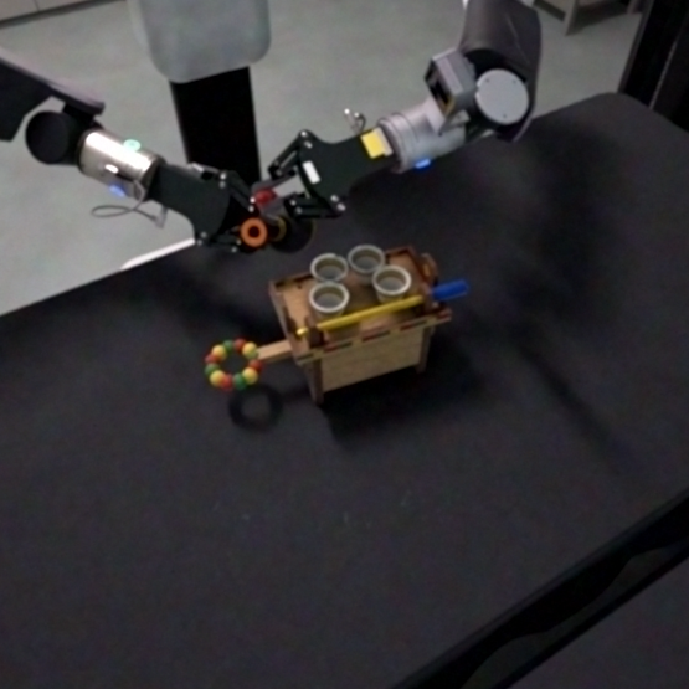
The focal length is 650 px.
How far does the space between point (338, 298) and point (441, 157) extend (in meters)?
0.453

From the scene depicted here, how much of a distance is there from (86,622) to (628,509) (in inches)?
21.12

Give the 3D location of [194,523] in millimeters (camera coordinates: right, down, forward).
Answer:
(-151, 179, 667)

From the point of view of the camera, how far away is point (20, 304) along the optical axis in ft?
5.995

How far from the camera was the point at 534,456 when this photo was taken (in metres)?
0.708

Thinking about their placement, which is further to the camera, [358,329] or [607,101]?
[607,101]

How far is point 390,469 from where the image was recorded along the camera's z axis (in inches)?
27.55

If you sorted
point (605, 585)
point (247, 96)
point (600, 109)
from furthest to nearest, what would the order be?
1. point (600, 109)
2. point (247, 96)
3. point (605, 585)

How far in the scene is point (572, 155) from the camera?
1.024m

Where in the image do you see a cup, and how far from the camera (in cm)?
(396, 287), 70.3 cm

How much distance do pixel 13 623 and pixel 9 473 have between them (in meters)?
0.157

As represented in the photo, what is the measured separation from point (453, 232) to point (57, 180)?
1.716 meters

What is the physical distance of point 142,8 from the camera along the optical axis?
0.829m

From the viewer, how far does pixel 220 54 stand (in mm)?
898

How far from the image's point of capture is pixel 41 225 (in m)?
2.024

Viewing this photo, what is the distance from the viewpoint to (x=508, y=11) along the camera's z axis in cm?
73.1

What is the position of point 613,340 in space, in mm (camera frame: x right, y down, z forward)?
(333, -5, 801)

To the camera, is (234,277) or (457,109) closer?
(457,109)
